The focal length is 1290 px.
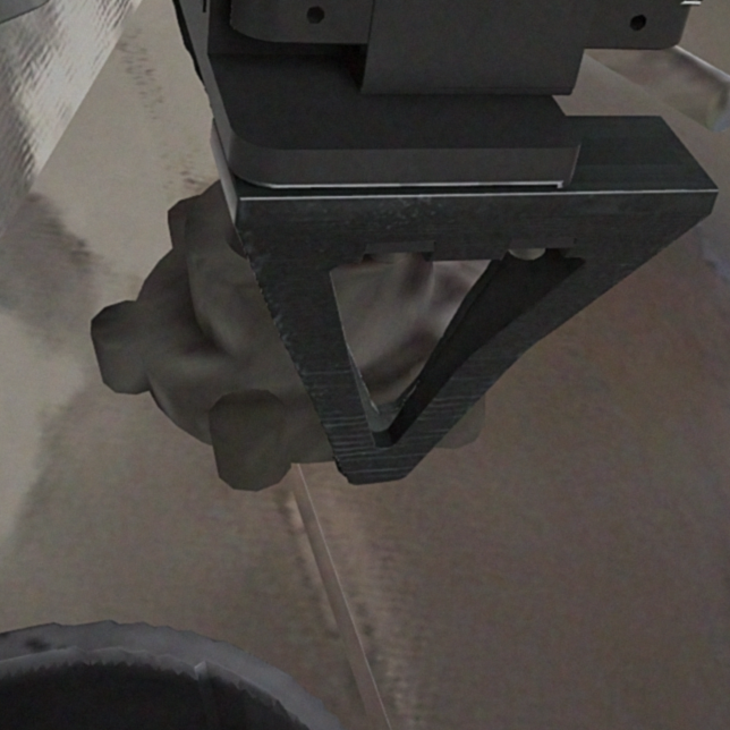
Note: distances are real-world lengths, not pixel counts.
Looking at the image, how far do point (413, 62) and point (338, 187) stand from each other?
0.067 feet

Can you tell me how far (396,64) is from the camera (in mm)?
170

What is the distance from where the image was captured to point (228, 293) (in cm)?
23.2

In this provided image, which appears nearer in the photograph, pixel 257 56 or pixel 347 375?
pixel 257 56

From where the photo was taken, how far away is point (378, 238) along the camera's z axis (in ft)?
0.562

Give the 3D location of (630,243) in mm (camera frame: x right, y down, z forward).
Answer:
(38, -17, 184)

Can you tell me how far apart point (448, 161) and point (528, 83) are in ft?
0.067

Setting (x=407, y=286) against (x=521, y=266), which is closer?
(x=521, y=266)

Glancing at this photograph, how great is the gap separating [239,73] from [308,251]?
2.5 cm

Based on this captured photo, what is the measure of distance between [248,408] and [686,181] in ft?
0.296

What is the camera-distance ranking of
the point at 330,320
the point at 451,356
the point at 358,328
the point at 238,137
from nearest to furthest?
the point at 238,137, the point at 330,320, the point at 451,356, the point at 358,328

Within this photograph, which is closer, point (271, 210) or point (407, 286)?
point (271, 210)

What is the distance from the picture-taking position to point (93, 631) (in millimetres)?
161

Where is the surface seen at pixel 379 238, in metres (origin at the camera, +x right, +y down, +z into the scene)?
(0.002, -0.017, 0.171)

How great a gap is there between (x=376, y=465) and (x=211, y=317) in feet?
0.141

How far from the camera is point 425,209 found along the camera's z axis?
0.168m

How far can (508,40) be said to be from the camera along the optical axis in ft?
0.563

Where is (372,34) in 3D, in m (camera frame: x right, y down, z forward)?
(0.001, -0.043, 0.166)

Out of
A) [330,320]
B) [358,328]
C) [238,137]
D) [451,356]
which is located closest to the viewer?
[238,137]

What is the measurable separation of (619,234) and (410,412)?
0.056 meters

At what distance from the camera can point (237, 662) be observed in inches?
6.18

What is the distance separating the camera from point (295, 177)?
0.529 feet

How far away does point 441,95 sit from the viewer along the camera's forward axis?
0.175 meters
